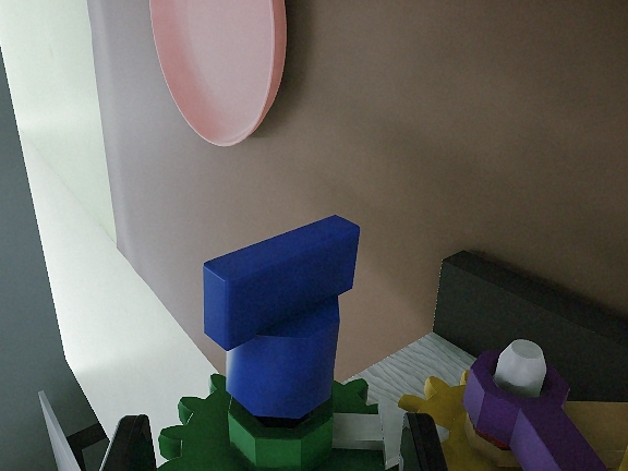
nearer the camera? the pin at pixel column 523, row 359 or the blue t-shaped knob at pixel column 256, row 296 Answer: The blue t-shaped knob
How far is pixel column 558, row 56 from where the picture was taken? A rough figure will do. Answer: 25 cm
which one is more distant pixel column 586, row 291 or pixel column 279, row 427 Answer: Pixel column 586, row 291
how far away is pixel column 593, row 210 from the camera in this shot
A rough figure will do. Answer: 26 cm
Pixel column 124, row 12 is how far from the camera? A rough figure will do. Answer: 61 cm
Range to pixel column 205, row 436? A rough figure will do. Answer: 19 cm
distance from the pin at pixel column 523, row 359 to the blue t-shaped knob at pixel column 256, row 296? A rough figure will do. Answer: 8 cm
